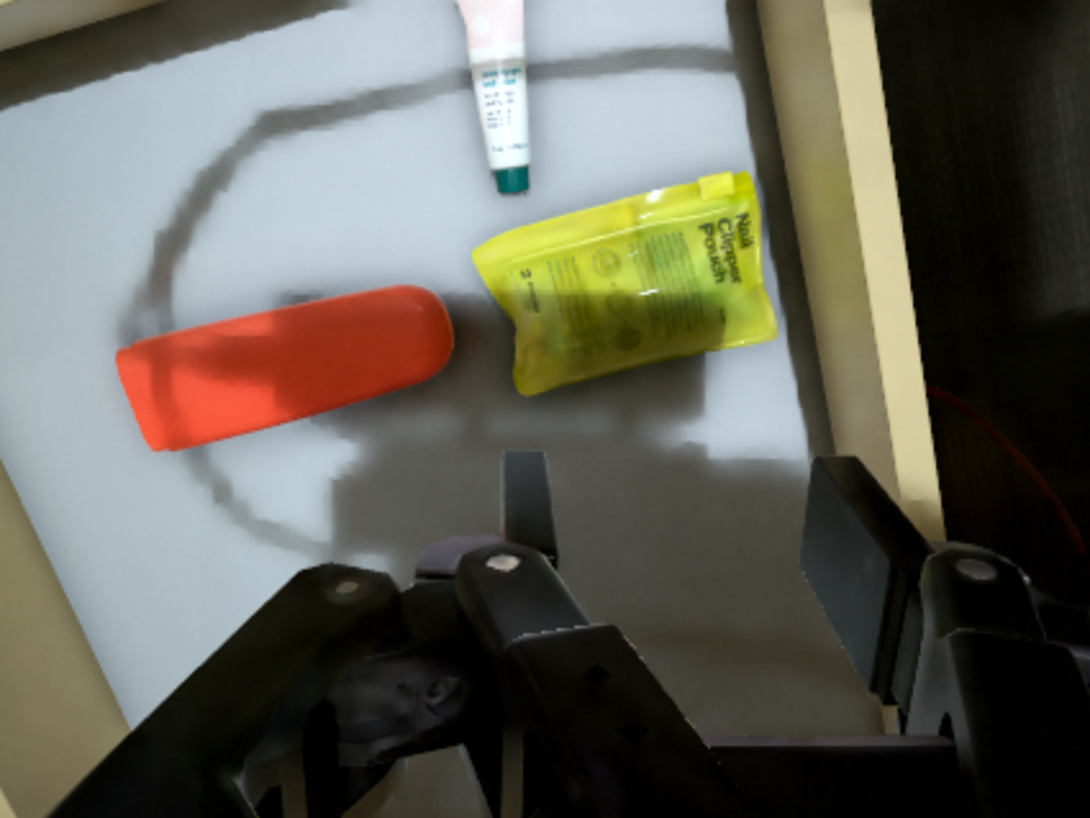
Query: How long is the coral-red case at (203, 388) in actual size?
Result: 12.0 centimetres.
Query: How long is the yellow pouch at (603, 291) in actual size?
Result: 9.1 centimetres.
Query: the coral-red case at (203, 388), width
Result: 4.0 centimetres.
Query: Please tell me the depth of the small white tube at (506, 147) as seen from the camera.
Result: 33.3 centimetres.
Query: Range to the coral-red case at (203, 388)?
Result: 35.8 centimetres.
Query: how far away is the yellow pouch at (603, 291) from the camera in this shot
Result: 34.2 centimetres.
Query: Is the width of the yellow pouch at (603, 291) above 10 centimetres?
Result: No.
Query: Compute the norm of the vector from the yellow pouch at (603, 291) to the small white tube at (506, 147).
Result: 5.8 centimetres.
